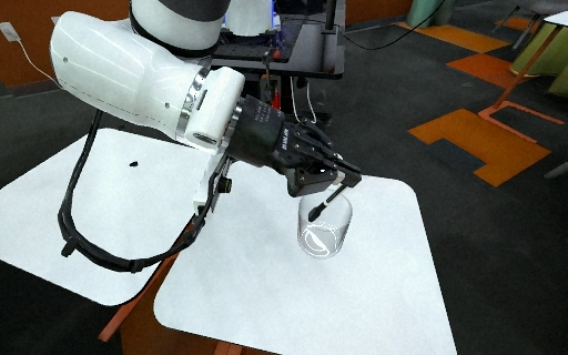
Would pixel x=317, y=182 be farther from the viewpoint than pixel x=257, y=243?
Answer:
no
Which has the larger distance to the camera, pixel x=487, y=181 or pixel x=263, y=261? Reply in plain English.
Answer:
When pixel x=487, y=181 and pixel x=263, y=261 are compared by camera distance, the farther is pixel x=487, y=181.
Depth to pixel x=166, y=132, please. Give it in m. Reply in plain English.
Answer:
The estimated depth of pixel x=166, y=132 from the camera is 0.277 m.
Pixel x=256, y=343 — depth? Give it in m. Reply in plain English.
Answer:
Pixel x=256, y=343 has a depth from the camera of 0.344 m.
